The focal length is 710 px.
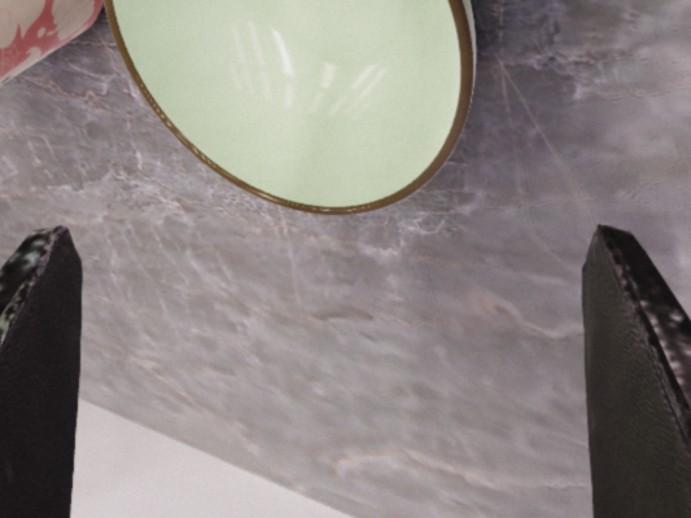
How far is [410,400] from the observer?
400mm

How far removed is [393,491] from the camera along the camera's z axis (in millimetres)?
477

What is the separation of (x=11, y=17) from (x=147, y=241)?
0.17 metres

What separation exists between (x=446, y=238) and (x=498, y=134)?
61mm

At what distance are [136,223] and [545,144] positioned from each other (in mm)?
240

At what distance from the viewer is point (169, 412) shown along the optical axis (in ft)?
1.79

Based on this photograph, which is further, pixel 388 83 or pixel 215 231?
pixel 215 231

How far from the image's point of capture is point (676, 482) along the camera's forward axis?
8.5 centimetres

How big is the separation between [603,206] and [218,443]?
377mm

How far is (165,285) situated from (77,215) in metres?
0.07

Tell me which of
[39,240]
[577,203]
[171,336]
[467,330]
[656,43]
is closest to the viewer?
[39,240]

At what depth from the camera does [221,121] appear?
26.2cm

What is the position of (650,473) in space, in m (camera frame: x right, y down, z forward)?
(0.040, 0.028, 0.093)

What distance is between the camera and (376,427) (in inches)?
17.10

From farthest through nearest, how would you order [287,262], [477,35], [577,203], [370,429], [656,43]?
[370,429]
[287,262]
[577,203]
[477,35]
[656,43]

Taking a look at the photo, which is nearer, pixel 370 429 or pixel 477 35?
pixel 477 35

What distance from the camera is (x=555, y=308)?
0.31m

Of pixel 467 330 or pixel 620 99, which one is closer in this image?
pixel 620 99

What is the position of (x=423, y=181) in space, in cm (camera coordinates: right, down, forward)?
(2.4, -2.4, 22.0)

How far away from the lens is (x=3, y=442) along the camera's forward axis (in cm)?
9.7

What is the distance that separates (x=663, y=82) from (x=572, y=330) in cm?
12.5

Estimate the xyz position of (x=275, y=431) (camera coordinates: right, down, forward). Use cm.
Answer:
(-4.8, 11.9, 49.4)

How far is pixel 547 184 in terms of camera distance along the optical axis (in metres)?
0.27
